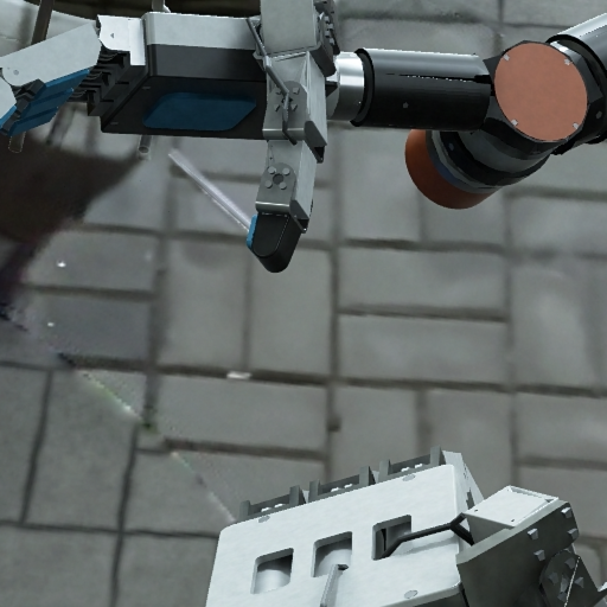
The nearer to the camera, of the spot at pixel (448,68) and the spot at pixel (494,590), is the spot at pixel (494,590).
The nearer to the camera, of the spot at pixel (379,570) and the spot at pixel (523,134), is the spot at pixel (379,570).
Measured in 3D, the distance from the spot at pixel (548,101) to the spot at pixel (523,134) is three centimetres.
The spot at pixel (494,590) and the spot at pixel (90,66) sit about forty-eight centimetres from each other.
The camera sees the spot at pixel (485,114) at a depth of one hundred twenty centimetres.
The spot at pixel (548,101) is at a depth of one hundred twenty-three centimetres.
